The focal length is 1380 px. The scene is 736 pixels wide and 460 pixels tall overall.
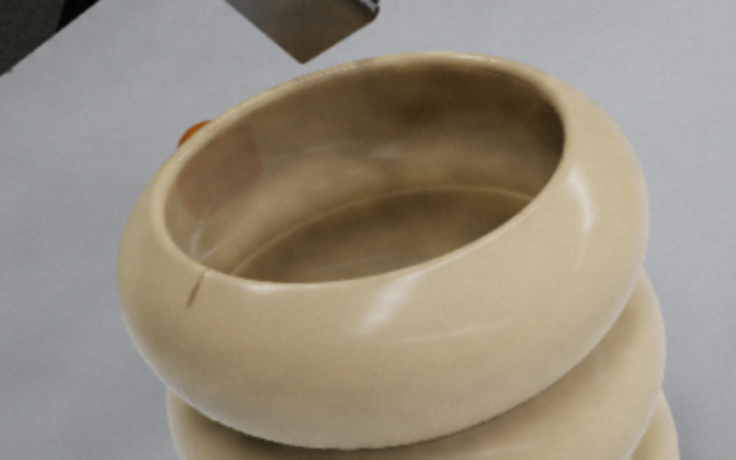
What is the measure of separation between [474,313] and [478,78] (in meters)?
0.089

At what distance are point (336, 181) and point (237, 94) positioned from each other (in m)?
0.214

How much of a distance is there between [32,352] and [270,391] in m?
0.197

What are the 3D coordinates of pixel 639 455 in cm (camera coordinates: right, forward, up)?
(5.5, 28.2, -4.6)

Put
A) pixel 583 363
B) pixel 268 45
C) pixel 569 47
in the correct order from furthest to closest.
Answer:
pixel 268 45
pixel 569 47
pixel 583 363

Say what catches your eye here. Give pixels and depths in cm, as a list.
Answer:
- cream ribbed jar (478, 373): 23.0 cm

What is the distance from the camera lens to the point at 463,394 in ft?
0.760

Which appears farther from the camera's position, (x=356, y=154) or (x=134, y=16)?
(x=134, y=16)

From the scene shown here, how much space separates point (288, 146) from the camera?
316mm

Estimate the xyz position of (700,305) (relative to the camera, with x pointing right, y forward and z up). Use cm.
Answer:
(8.8, 36.5, -2.0)

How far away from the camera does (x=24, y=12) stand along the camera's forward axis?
7.785 feet

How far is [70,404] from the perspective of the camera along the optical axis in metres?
0.388

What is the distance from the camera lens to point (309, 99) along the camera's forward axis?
0.311m

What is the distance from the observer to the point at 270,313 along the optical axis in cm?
23.4

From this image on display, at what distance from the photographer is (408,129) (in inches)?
12.48

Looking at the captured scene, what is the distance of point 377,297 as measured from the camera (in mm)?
230

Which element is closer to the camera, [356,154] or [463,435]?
[463,435]

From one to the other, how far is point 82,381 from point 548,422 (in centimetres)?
18.5
